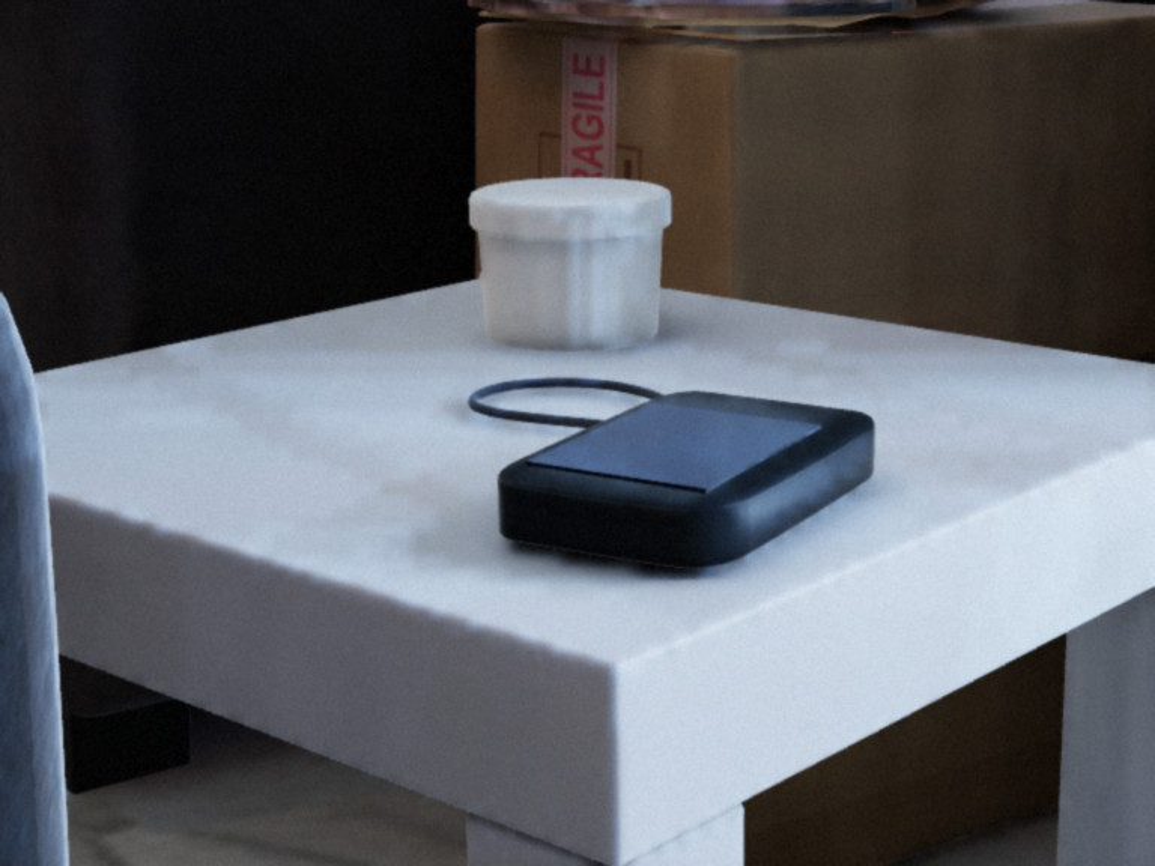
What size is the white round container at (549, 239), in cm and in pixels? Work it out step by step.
Real size ~ 6.4 cm
Opposite edges: (481, 264), (661, 264)
Size in the image = 661 - 481 = 180 px
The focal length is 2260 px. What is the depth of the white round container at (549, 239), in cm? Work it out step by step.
Distance from the camera = focal length * real size / size in the image = 2260 * 6.4 / 180 = 80.4 cm
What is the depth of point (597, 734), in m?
0.491
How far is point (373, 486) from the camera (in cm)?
62.3
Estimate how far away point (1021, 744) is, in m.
1.229
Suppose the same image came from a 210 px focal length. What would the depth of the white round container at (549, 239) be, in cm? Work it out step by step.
Distance from the camera = focal length * real size / size in the image = 210 * 6.4 / 180 = 7.5 cm
